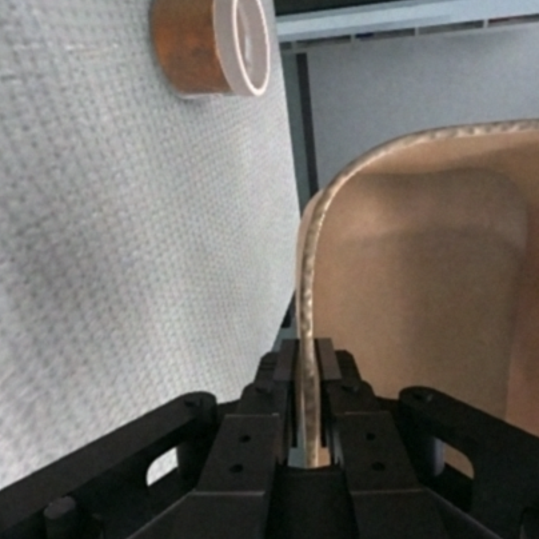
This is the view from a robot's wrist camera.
What side-to-side motion aligns the claw with the clear round jar at <179, 40>? I need it in inches. Left by 3.7 inches.
Give the vertical distance between the gripper's pointing direction and the clear round jar at <179, 40> in the hand-mounted camera view. I need it in inches. Up by 6.6 inches.
Going 5 inches along the direction the fingers point: short of the clear round jar at <179, 40> still? Yes.
